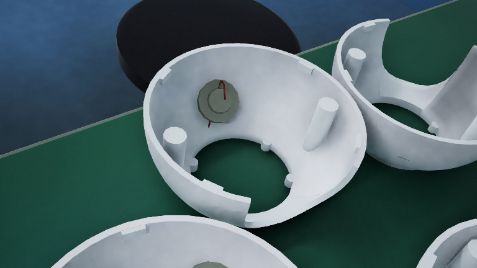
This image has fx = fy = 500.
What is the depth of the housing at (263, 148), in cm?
18.7
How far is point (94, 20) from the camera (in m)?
1.667
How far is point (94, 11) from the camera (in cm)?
170.3
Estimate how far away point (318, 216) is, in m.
0.188
